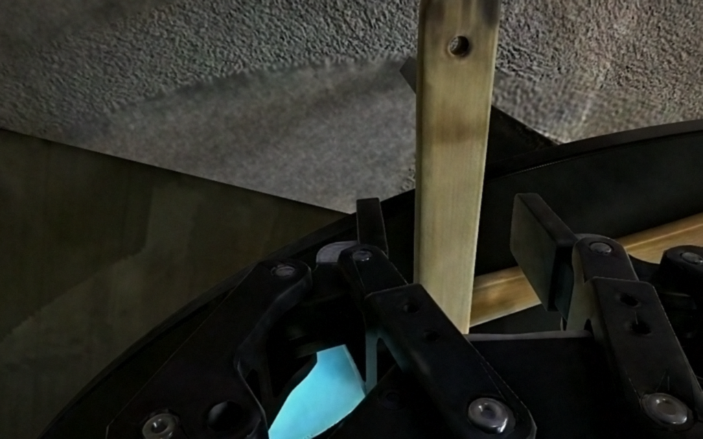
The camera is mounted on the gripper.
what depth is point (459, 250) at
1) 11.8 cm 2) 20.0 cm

2) 20.0 cm

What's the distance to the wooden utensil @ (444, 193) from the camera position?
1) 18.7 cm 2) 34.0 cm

1) 18.7 cm

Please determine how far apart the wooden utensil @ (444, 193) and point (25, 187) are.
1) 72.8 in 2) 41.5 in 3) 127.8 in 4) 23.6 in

2) 41.5 in

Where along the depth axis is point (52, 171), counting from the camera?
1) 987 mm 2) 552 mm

1) 987 mm

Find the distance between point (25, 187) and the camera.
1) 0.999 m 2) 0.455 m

1) 0.999 m

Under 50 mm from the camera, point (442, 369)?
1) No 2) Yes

1) No

